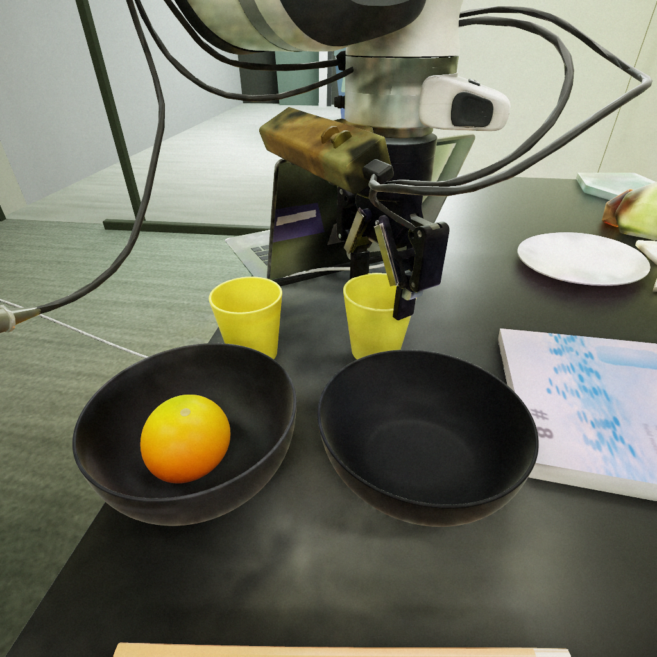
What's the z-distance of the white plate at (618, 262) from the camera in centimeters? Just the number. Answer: 69.6
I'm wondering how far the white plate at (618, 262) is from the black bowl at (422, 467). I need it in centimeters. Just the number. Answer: 55.5
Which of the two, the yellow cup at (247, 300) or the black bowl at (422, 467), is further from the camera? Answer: yellow cup
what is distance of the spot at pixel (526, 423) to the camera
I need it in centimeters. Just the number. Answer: 34.5
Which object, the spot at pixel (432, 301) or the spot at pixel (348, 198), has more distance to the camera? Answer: spot at pixel (432, 301)
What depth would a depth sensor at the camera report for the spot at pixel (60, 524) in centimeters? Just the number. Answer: 111.1
